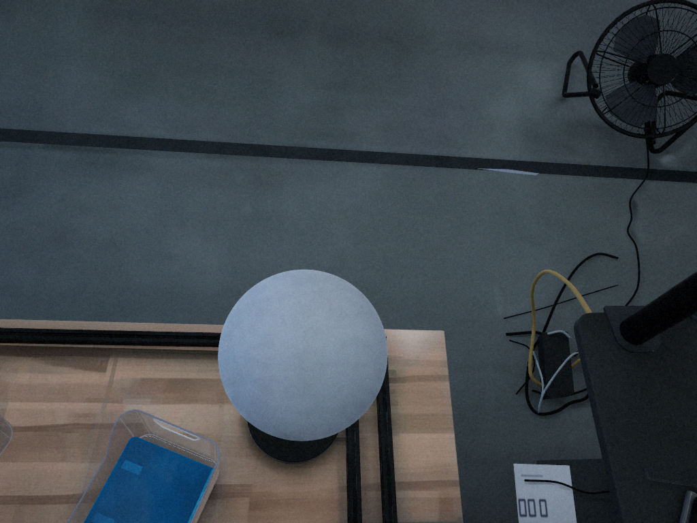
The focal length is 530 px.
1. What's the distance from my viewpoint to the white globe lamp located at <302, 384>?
The white globe lamp located at <302, 384> is at a depth of 20.5 inches.
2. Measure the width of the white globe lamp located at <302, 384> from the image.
From the image, the width of the white globe lamp located at <302, 384> is estimated at 7.1 inches.
